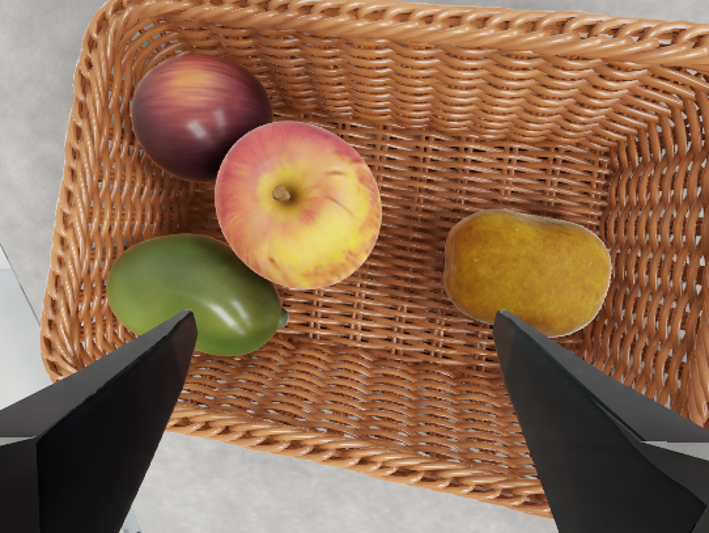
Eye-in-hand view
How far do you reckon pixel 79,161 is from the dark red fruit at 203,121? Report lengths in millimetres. 64 millimetres
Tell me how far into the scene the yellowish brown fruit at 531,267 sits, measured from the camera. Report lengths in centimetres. 17.4 centimetres
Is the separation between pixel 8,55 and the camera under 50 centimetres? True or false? true
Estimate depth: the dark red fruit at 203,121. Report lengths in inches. 7.3 inches
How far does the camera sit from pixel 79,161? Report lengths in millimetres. 196 millimetres
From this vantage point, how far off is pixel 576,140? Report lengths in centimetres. 21.4 centimetres
